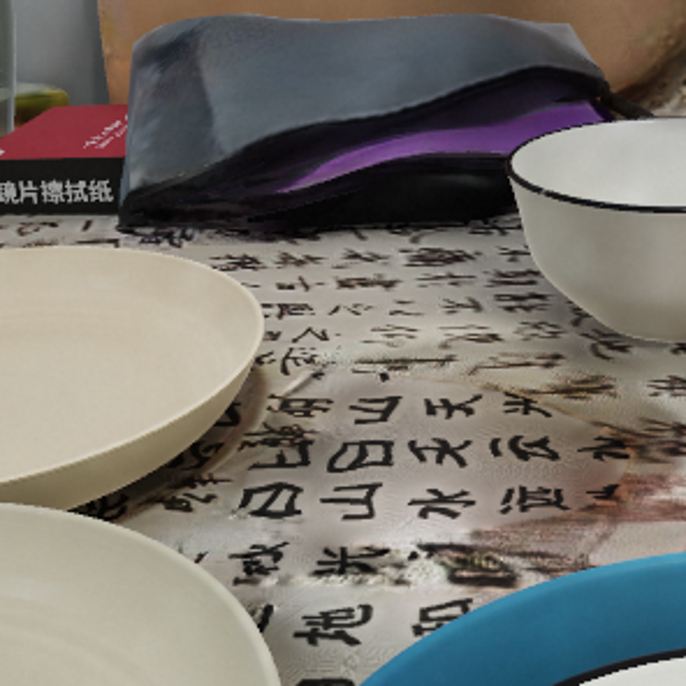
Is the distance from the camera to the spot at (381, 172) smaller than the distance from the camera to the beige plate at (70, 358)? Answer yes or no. No
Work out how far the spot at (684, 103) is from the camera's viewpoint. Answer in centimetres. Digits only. 73
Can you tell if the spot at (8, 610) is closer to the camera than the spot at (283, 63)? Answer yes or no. Yes
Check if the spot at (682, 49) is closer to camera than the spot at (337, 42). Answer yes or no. No
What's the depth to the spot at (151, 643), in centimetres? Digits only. 31
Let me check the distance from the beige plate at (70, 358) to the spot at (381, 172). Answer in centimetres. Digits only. 18
